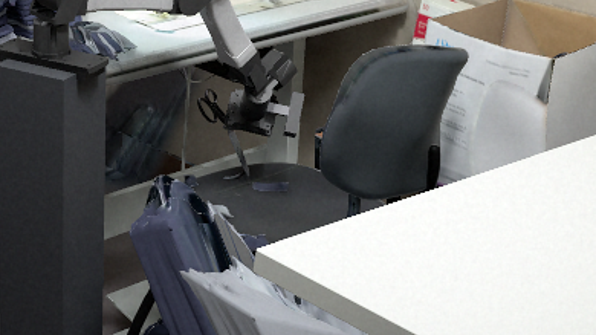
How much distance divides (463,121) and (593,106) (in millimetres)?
264

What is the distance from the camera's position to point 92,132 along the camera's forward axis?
265.2cm

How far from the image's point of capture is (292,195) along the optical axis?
3147mm

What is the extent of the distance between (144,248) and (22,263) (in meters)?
0.24

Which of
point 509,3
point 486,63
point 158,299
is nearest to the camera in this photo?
point 158,299

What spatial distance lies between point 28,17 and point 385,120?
30.97 inches

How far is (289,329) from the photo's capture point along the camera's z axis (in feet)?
8.26

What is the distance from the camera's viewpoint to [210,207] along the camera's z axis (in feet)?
8.59

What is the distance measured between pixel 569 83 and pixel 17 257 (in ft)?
3.61

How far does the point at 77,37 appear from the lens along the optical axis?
115.93 inches

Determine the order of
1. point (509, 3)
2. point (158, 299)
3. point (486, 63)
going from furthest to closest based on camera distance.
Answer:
point (509, 3) → point (486, 63) → point (158, 299)

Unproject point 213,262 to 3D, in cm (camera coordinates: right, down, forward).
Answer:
(-14.8, 16.5, 258.9)

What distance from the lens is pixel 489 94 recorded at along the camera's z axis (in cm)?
290.9

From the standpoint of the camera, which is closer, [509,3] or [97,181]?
[97,181]

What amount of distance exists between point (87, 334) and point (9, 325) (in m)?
0.15

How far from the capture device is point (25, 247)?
8.794 ft

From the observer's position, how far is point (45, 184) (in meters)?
2.61

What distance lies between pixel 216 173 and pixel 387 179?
1.798ft

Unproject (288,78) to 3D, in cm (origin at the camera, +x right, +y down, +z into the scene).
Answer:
(-2.0, -18.0, 300.1)

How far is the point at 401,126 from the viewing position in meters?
2.73

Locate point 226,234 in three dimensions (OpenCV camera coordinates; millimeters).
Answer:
(-126, 119, 2634)
